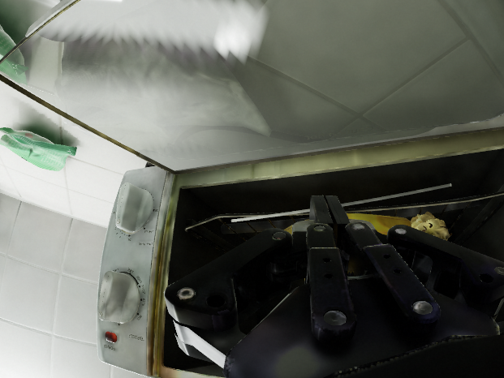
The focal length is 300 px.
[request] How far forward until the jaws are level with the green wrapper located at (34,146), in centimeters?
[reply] 6.9 centimeters
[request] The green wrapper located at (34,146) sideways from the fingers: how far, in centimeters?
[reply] 26.6 centimeters to the left
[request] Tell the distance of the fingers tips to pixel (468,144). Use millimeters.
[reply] 120 millimeters
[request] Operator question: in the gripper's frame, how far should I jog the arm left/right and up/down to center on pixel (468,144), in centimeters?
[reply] 11.3 centimeters to the right; 3.5 centimeters up
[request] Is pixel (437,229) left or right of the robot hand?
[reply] Right
